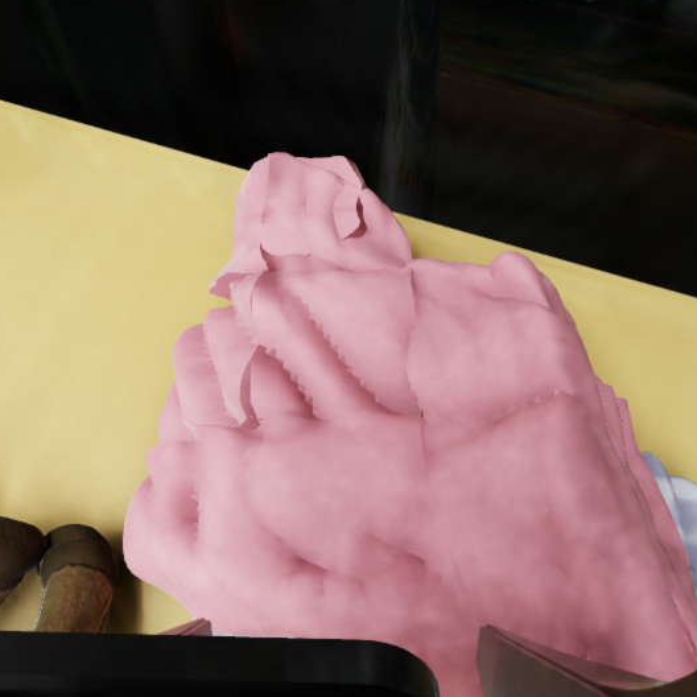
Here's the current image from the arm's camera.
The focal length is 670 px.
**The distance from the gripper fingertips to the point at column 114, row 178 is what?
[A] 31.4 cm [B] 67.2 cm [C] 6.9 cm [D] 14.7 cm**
A

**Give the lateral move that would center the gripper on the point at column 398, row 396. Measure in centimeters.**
Right 2.0 cm.

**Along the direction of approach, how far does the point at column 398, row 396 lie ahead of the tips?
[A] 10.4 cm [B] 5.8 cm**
A

